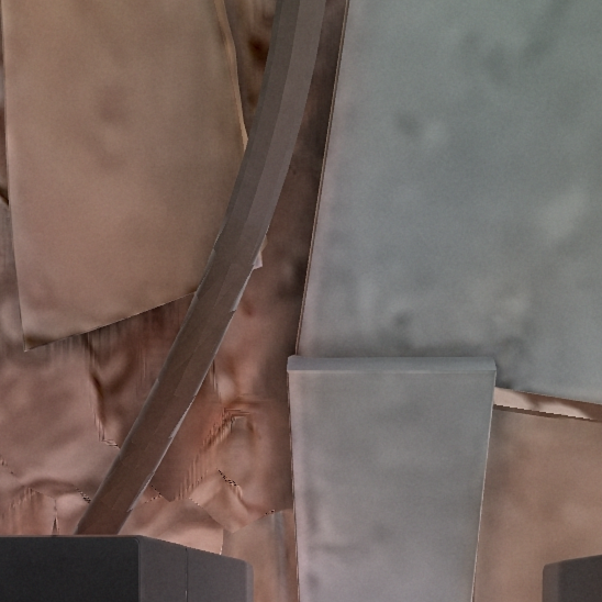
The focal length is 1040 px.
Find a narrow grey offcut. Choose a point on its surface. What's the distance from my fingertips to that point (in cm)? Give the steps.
Where the fingertips would meet: pixel (397, 586), depth: about 19.0 cm
Narrow grey offcut: pixel (397, 453), depth: about 17.7 cm
Ahead = object depth - fingertip depth = 17.7 - 19.0 = -1.3 cm
Right of the fingertips: about -0.1 cm
Down from the fingertips: about -2.6 cm
Distance = sqrt(ahead^2 + right^2 + down^2) = sqrt((-1.3)^2 + (-0.1)^2 + (-2.6)^2) = 2.9 cm
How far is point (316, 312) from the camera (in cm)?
17.1
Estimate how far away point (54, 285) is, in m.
0.173
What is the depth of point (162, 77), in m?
0.162
